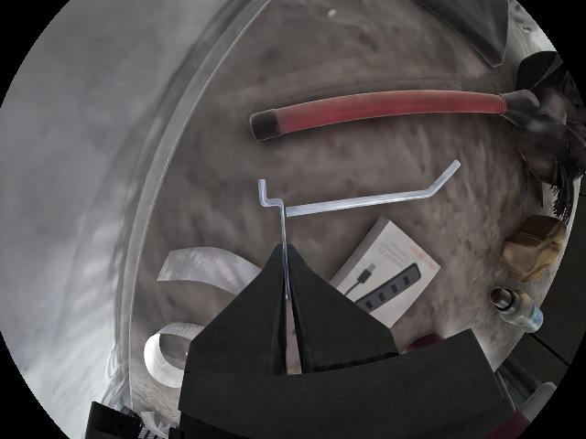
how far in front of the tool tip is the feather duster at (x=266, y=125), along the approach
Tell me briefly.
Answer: To be level with the feather duster at (x=266, y=125), the gripper must still advance 33 millimetres.
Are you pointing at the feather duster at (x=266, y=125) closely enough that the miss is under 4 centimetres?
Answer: nope
